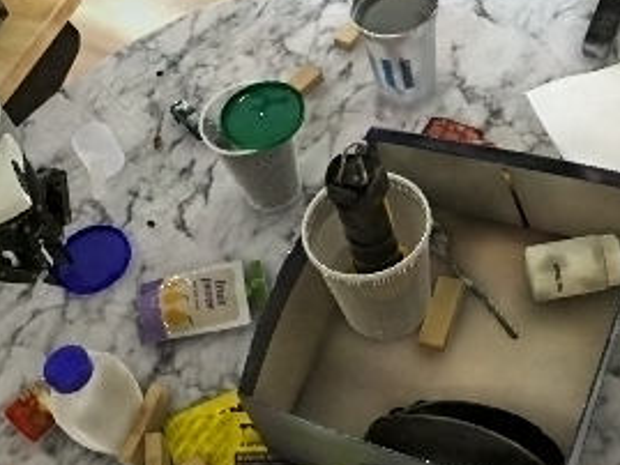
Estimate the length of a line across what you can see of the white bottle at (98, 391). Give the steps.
True size ≈ 8.2 cm
Endpoints: (75, 439), (116, 356)
Size in the image = √((116 − 75)² + (439 − 356)²) = 93 px
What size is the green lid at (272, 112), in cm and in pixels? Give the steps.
True size ≈ 8.7 cm
Endpoints: (221, 129), (304, 102)
Size in the image = √((304 − 221)² + (129 − 102)²) = 87 px
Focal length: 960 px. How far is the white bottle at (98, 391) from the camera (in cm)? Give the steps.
Depth = focal length × true size ÷ size in the image = 960 × 8.2 ÷ 93 = 84.6 cm
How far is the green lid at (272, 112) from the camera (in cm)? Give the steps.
Depth = focal length × true size ÷ size in the image = 960 × 8.7 ÷ 87 = 96.0 cm
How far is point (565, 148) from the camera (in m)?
1.025
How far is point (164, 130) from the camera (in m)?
1.149
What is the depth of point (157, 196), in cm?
109.0
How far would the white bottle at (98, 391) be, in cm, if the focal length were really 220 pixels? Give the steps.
Depth = focal length × true size ÷ size in the image = 220 × 8.2 ÷ 93 = 19.4 cm
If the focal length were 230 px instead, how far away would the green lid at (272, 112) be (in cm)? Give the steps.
Depth = focal length × true size ÷ size in the image = 230 × 8.7 ÷ 87 = 23.0 cm
